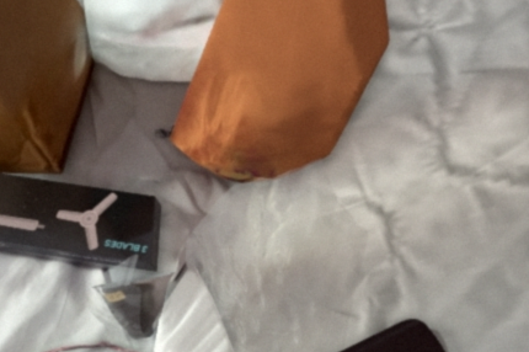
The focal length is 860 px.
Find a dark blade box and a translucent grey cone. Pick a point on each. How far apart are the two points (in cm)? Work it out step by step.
Dark blade box: pixel (20, 218), depth ≈ 143.0 cm
Translucent grey cone: pixel (124, 294), depth ≈ 125.9 cm
Difference in the image plane ≈ 23.5 cm
Depth difference = 143.0 - 125.9 = 17.1 cm
Distance = √(difference in the image plane² + depth difference²) = √(23.5² + 17.1²) = 29.1 cm
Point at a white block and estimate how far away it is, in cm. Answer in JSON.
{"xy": [145, 8], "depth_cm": 152.3}
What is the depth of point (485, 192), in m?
1.352
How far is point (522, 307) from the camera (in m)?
1.252
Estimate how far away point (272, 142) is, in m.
1.360
